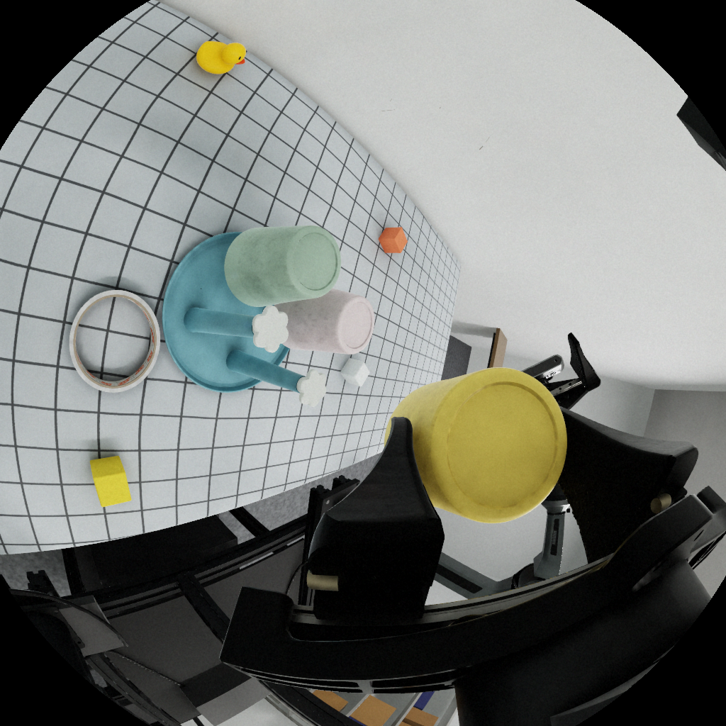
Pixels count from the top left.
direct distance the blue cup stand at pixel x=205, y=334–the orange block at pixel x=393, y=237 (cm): 35.4
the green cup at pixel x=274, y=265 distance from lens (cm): 19.0
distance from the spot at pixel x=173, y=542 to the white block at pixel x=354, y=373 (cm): 63.2
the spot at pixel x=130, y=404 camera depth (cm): 21.8
